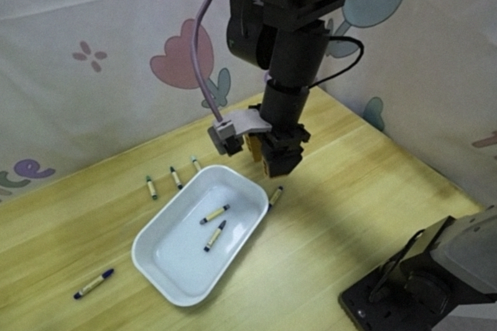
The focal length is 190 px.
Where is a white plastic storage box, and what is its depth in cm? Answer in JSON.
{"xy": [172, 259], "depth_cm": 37.2}
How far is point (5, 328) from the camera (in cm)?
33.4
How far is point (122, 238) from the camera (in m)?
0.402
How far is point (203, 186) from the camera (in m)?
0.426
